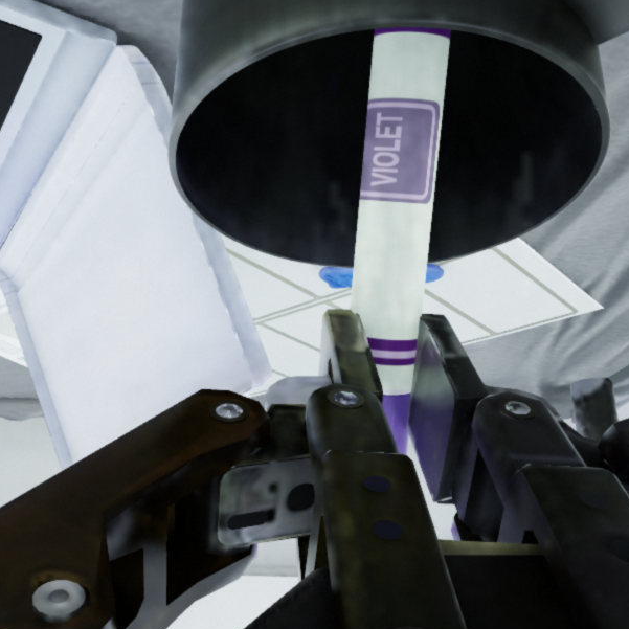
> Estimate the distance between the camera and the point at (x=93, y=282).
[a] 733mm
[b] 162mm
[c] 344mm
[c]
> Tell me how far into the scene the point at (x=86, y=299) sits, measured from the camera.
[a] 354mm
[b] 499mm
[a]
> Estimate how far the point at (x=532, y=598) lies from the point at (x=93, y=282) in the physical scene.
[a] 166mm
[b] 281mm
[b]
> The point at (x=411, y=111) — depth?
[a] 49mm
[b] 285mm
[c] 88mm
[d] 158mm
[d]
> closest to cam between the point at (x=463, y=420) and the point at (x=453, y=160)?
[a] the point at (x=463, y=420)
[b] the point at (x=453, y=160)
[a]
